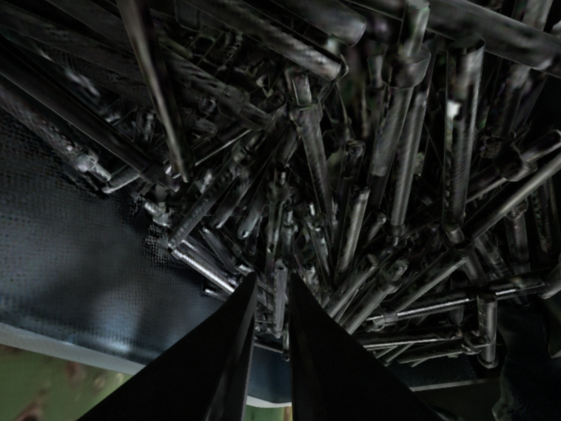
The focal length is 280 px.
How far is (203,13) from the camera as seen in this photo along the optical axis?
73 millimetres

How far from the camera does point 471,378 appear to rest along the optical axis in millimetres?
175

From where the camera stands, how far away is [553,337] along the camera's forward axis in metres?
0.131

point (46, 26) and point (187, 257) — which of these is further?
point (187, 257)

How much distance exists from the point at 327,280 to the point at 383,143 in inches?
3.14

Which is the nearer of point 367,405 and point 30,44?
point 367,405

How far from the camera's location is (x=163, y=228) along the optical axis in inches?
5.55

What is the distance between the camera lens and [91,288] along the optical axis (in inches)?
3.87

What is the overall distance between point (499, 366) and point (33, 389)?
0.234 m

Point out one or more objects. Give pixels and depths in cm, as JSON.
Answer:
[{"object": "grey metal rod", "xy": [280, 272], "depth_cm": 12.4}]

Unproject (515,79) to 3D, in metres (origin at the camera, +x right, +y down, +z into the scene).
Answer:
(0.053, -0.029, 0.063)

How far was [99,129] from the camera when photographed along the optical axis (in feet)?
0.281

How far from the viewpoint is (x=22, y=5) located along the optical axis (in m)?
0.085

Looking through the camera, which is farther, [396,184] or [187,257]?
[187,257]

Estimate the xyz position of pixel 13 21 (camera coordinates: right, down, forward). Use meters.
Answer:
(-0.068, -0.048, 0.072)

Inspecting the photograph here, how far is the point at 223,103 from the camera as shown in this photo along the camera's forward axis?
7.4 cm

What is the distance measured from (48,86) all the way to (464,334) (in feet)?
0.590
